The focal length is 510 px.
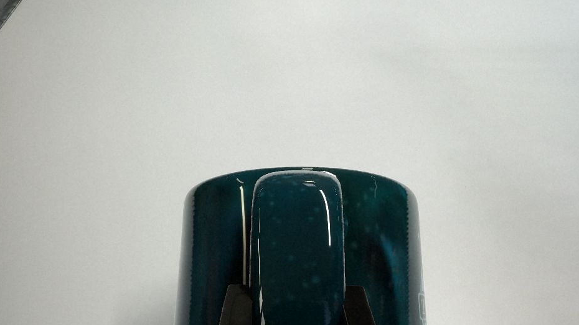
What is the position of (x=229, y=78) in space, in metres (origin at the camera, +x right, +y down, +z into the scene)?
(-0.056, -0.078, 0.472)

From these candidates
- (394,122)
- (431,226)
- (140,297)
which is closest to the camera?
(140,297)

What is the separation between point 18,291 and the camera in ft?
0.927

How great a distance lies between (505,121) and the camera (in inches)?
17.11

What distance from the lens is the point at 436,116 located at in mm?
436

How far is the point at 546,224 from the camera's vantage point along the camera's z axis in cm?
34.1

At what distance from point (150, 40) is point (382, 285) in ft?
1.421

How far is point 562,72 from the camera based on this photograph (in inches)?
19.91

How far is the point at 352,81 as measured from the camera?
18.74 inches

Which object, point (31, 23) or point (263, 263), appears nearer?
point (263, 263)

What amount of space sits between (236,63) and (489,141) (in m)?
0.241

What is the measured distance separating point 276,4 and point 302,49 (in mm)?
117

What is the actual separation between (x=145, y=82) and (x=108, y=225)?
0.179 m

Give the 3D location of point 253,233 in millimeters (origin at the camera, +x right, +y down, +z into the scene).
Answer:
(-10, 19, 133)

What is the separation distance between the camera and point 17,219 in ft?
1.066

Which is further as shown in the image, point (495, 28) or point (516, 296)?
point (495, 28)

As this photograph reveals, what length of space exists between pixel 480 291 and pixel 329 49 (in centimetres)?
30.6

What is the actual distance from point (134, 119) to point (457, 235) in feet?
0.869

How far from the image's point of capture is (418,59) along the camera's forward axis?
1.691 ft

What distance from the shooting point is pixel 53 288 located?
28.5cm

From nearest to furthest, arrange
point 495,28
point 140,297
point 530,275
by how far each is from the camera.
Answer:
point 140,297, point 530,275, point 495,28

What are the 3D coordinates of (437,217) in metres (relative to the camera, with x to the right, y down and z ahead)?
(0.099, 0.037, 0.342)

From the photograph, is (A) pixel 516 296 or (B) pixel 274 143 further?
(B) pixel 274 143
